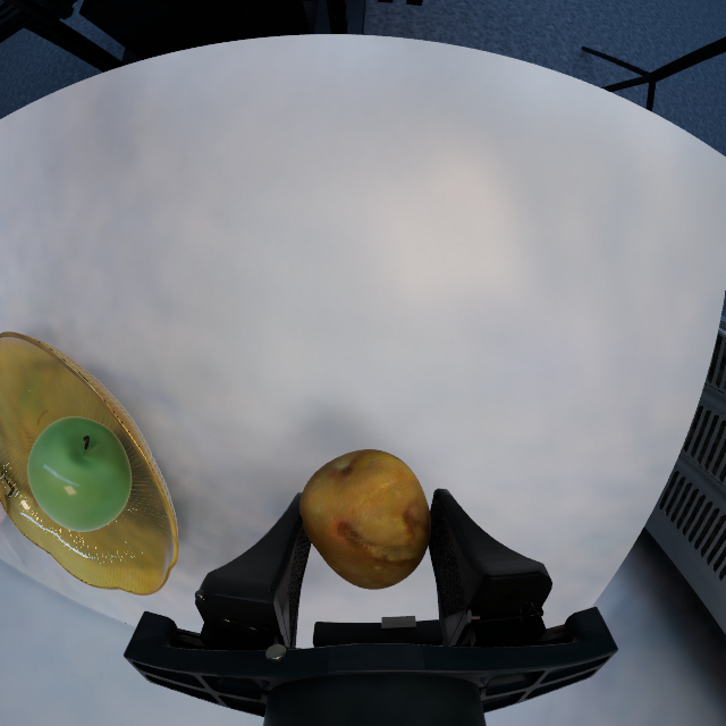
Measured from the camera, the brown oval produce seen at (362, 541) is 0.12 metres away.
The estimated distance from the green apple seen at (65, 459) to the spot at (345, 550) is 0.18 metres.
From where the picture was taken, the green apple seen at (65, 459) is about 0.16 metres away.
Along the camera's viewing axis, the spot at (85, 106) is 0.15 metres out.
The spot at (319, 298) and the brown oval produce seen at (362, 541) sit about 0.13 metres from each other.
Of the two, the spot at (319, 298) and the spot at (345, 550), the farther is the spot at (319, 298).
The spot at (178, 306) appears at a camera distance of 0.20 metres.
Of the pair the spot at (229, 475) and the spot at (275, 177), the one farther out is the spot at (229, 475).
